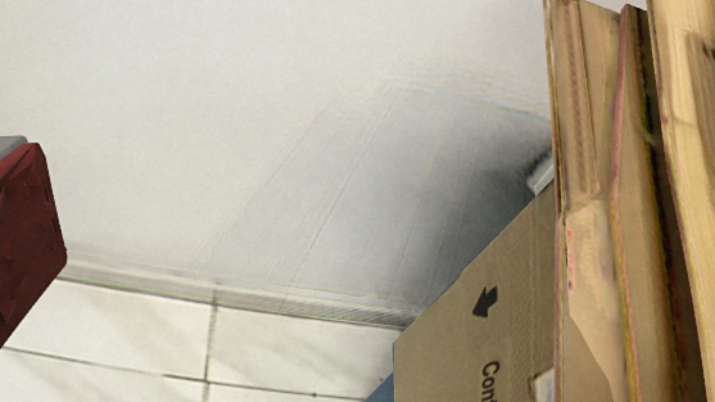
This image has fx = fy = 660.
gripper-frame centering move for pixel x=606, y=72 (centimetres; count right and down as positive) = [10.3, 6.3]
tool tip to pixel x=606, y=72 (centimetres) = 31.4
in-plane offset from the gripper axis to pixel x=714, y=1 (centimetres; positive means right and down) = [17.0, 2.0]
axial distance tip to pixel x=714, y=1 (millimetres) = 302
